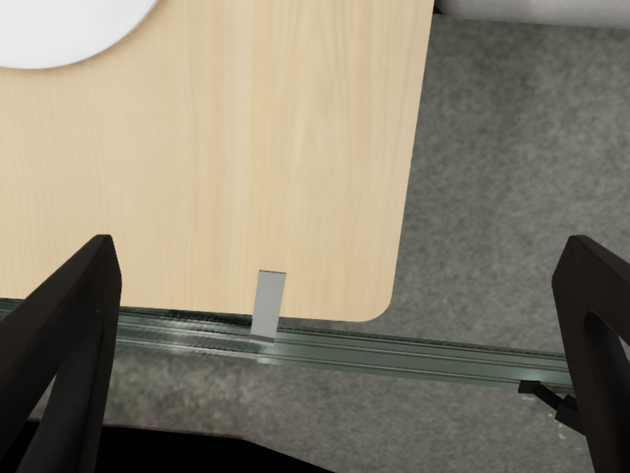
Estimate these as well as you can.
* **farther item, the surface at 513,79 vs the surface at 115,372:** surface at 115,372
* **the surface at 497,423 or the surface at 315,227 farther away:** surface at 497,423
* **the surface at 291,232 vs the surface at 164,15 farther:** surface at 291,232
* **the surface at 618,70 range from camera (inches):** 39.8
